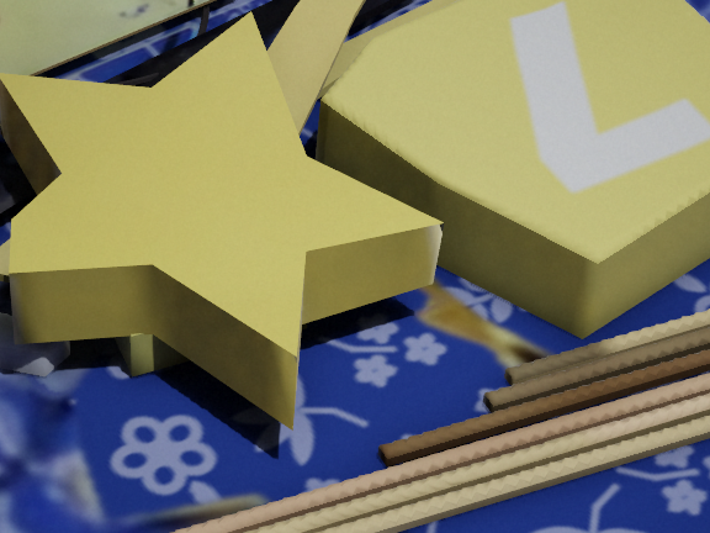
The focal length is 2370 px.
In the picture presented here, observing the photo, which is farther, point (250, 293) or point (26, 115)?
point (26, 115)

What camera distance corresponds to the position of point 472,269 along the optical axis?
47.0 cm

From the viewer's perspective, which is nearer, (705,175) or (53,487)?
(53,487)

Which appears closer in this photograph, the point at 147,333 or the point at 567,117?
the point at 147,333

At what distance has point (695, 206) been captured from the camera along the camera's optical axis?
0.462 meters

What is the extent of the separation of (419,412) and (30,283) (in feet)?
0.255

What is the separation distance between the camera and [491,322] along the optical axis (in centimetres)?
46.6

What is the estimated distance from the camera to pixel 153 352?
447 mm

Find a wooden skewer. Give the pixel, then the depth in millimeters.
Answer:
(705, 429), 445 millimeters

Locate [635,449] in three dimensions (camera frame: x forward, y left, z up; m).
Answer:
(0.440, -0.052, -0.034)

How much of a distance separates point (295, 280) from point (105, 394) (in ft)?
0.154

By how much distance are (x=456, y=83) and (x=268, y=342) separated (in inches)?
3.43

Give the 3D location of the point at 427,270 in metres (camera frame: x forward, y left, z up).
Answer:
(0.452, -0.014, -0.001)

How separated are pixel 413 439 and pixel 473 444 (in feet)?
0.037

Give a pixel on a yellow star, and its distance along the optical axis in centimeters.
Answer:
(134, 217), 43.7 centimeters

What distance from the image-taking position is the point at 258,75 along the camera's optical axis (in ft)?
1.522

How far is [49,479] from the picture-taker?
43.3 centimetres

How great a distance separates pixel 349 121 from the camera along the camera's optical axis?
1.550ft

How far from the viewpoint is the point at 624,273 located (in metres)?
0.458
